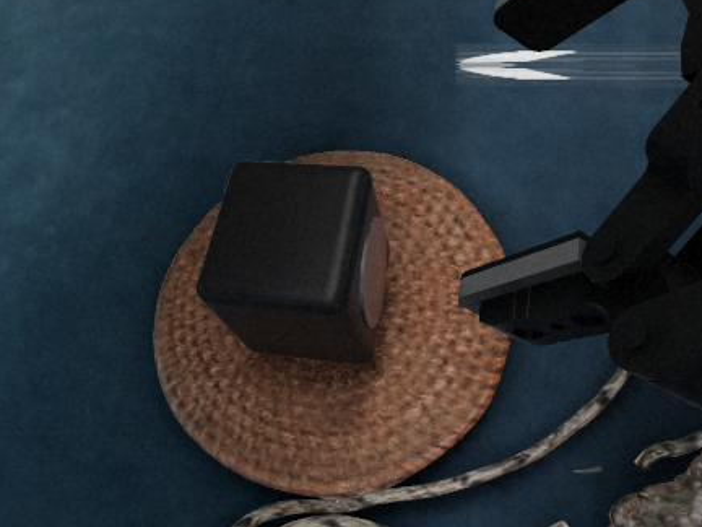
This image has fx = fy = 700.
- how far the glass tube at x=528, y=64 from the small speaker at x=275, y=252
(in cm) Answer in JSON.
- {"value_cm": 16.8}
- For the log: distance between the spot at pixel x=49, y=457 and the spot at pixel x=72, y=493, in cm? Answer in JSON.
- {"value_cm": 2.0}
- How far back from the lens is the small speaker at x=275, y=252, in cm? Answer in JSON.
- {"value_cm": 24.0}
- please estimate depth for the glass tube at x=528, y=64
(in cm) Answer in JSON.
- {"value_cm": 33.1}
- Please compare the spot at pixel x=290, y=31 and the spot at pixel x=72, y=493 and say which is nearer to the camera. Answer in JSON.
- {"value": "spot at pixel x=72, y=493"}
